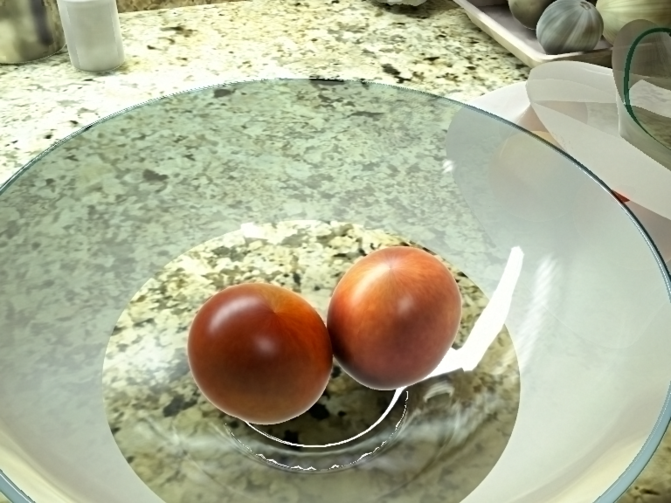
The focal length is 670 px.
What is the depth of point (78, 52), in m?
0.585
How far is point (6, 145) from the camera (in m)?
0.508
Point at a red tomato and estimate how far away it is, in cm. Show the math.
Pixel: (240, 350)
Edges: (186, 353), (332, 353)
Size in pixels = 332 - 186 = 146 px
True size ≈ 6.6 cm
Distance from the camera = focal length · true size / size in pixels = 670 · 6.6 / 146 = 30.3 cm
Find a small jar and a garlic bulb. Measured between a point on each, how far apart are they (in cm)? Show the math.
Small jar: pixel (102, 41), depth ≈ 58.1 cm
Garlic bulb: pixel (577, 26), depth ≈ 59.5 cm
Difference in the image plane ≈ 41.6 cm
Depth difference = 59.5 - 58.1 = 1.4 cm
Straight-line distance = √(difference in the image plane² + depth difference²) = √(41.6² + 1.4²) = 41.6 cm
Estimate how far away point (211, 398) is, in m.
0.297
